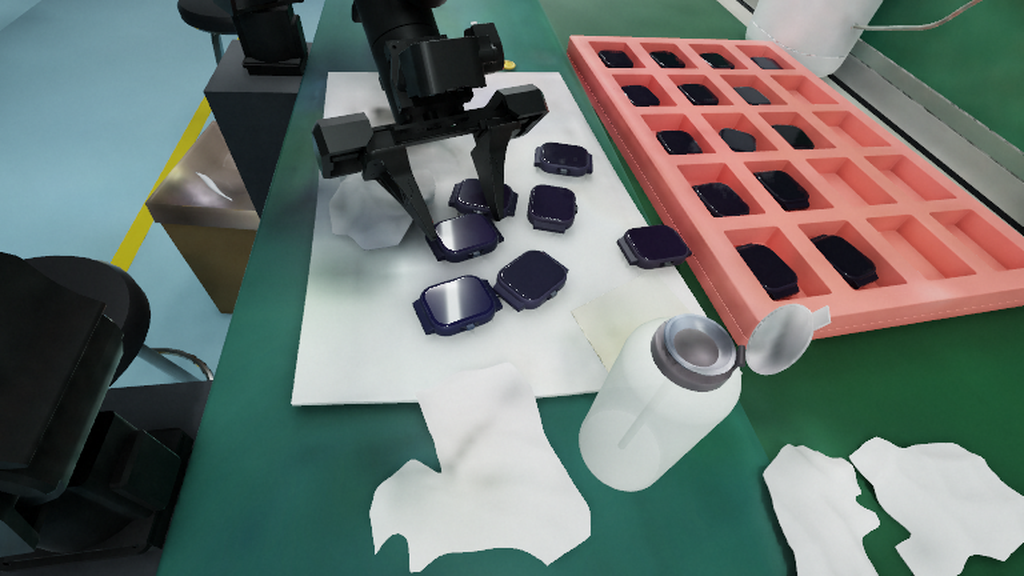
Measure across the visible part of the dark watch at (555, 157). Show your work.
True size ≈ 6.1 cm
Opposite edges: (534, 155), (593, 163)
Size in the image = √((593 − 534)² + (163 − 155)²) = 60 px
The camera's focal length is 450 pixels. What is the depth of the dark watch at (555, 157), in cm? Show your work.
Distance from the camera = focal length × true size ÷ size in the image = 450 × 6.1 ÷ 60 = 45.8 cm
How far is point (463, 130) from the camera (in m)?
0.375
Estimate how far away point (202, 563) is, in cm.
23.3
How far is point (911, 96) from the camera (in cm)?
64.0
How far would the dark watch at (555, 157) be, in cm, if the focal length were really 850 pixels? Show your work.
Distance from the camera = focal length × true size ÷ size in the image = 850 × 6.1 ÷ 60 = 86.4 cm
